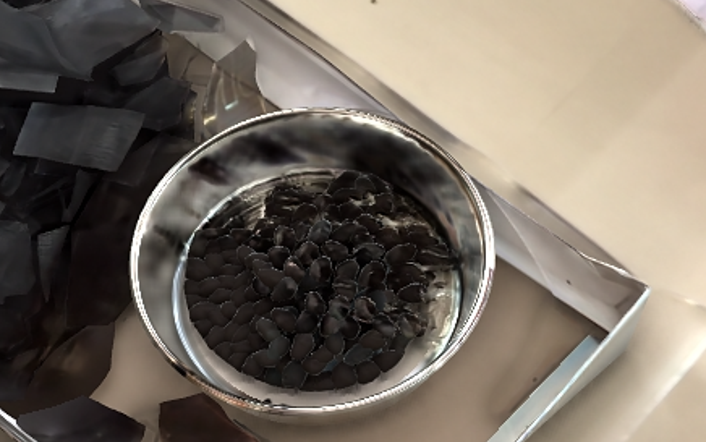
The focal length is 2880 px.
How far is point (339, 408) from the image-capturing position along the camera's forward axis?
5.378 feet

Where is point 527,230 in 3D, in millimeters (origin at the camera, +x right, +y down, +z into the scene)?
(103, 6, 1711)

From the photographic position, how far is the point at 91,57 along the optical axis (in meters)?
1.77

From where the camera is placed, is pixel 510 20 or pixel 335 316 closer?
pixel 335 316

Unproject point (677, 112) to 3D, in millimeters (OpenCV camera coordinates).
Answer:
(202, -67, 1791)

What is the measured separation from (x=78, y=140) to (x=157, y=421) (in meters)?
0.18

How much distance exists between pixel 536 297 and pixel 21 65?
13.46 inches

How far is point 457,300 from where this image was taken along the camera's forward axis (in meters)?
1.72

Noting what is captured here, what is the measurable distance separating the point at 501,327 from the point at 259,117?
194mm

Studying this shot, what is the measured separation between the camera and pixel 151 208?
1.72m

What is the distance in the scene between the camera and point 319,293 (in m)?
1.71

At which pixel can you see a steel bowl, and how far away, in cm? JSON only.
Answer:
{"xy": [159, 255], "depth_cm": 172.5}

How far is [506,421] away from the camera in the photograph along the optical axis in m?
1.68

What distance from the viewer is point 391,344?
1705 millimetres

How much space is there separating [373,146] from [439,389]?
0.16 meters

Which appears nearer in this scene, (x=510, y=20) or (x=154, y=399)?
(x=154, y=399)

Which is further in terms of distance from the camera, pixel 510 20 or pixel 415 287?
pixel 510 20

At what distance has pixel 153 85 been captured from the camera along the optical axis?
179.1 cm
